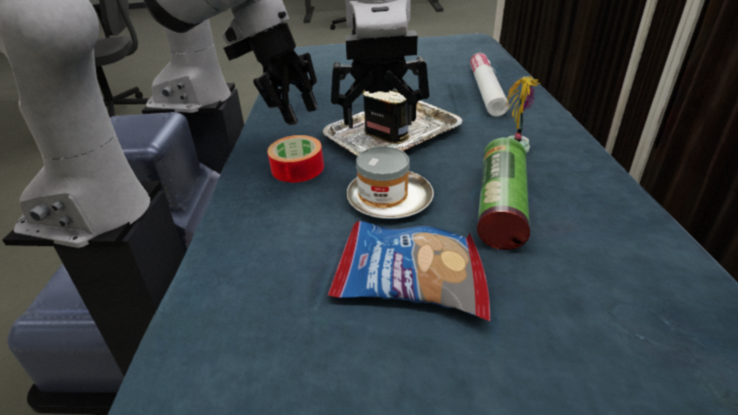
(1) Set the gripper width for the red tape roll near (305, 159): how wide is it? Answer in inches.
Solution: 3.9
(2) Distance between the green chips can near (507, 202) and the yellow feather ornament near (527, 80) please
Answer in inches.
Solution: 9.2
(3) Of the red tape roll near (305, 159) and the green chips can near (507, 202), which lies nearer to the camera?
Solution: green chips can
